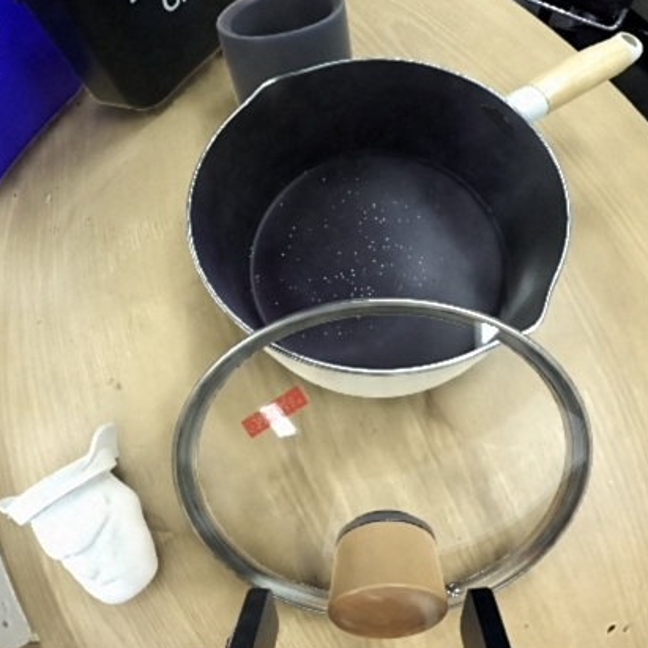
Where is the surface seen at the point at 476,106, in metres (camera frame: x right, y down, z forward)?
(0.077, -0.115, 0.169)

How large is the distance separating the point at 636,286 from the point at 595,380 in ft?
0.254

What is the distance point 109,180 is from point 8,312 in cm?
13.8

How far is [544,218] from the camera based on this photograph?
0.512 feet

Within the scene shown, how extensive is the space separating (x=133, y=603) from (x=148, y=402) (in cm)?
13.1

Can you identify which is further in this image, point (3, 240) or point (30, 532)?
point (3, 240)

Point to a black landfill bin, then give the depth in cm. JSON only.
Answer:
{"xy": [108, 26], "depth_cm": 18.7}

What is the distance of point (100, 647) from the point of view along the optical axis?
0.169 m

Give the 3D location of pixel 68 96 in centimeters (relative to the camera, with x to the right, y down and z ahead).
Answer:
(-28.9, -24.7, 31.4)

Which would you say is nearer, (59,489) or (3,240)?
(59,489)

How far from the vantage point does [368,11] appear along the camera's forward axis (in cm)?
30.6

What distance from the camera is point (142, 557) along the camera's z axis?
0.159 meters

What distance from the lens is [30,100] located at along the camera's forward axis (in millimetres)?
275

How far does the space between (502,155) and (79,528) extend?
28.5cm

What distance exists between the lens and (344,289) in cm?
21.3

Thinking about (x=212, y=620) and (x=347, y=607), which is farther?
(x=212, y=620)

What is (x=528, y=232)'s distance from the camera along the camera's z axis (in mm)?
176

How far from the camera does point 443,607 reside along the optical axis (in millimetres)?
87

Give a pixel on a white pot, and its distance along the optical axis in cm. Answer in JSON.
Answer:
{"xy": [409, 213], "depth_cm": 22.3}

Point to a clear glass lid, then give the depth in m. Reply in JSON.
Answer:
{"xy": [357, 405], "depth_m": 0.110}
